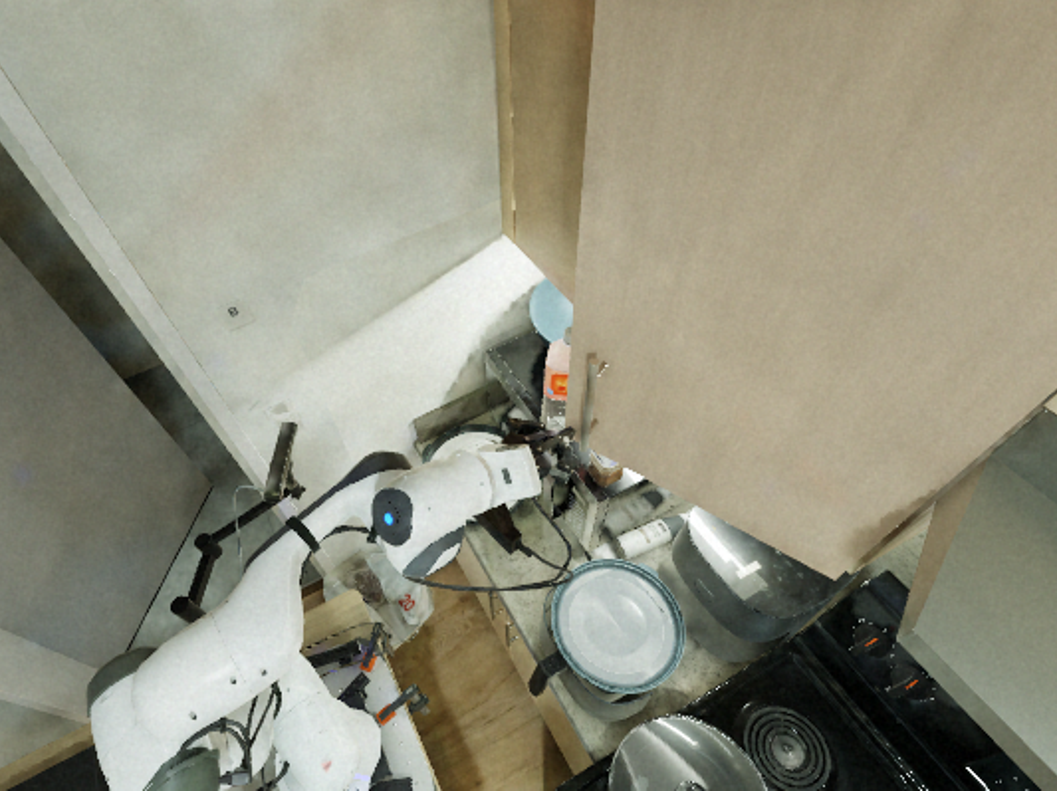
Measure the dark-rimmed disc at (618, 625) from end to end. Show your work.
Actual size: about 25.9 cm
Endpoints: (618, 559), (618, 693)
Size in the image = 693 - 559 = 134 px
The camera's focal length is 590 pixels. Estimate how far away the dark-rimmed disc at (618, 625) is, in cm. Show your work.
Distance from the camera = focal length * actual size / size in the image = 590 * 25.9 / 134 = 114.0 cm
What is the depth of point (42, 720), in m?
1.83
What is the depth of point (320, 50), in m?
0.86
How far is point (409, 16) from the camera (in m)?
0.88
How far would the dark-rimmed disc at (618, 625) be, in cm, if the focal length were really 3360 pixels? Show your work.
Distance from the camera = focal length * actual size / size in the image = 3360 * 25.9 / 134 = 649.4 cm
